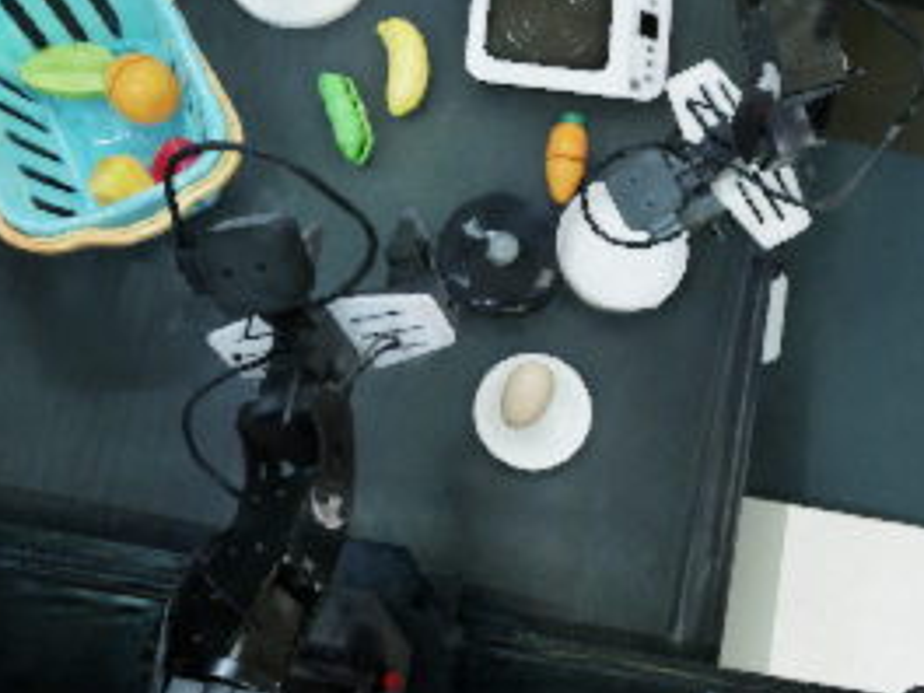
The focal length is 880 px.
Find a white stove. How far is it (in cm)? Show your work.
Location: (579, 43)
Endpoints: (472, 4), (668, 27)
Apparent size = √((668 - 472)² + (27 - 4)²) = 197 px
Real size ≈ 18.1 cm
Distance from the camera = focal length · real size / apparent size = 880 · 18.1 / 197 = 80.9 cm
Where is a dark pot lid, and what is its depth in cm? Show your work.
Location: (495, 236)
Endpoints: (502, 192), (502, 322)
Apparent size = 322 - 192 = 130 px
Real size ≈ 11.8 cm
Distance from the camera = focal length · real size / apparent size = 880 · 11.8 / 130 = 79.9 cm
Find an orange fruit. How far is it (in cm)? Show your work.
Location: (145, 99)
Endpoints: (123, 118), (171, 70)
Apparent size = √((171 - 123)² + (118 - 70)²) = 68 px
Real size ≈ 5.8 cm
Distance from the camera = focal length · real size / apparent size = 880 · 5.8 / 68 = 75.1 cm
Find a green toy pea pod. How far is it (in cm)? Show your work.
Location: (344, 134)
Endpoints: (329, 74), (356, 160)
Apparent size = √((356 - 329)² + (160 - 74)²) = 90 px
Real size ≈ 8.0 cm
Distance from the camera = focal length · real size / apparent size = 880 · 8.0 / 90 = 78.2 cm
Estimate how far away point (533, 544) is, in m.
0.753
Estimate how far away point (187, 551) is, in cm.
73.2
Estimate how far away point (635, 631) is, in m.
0.748
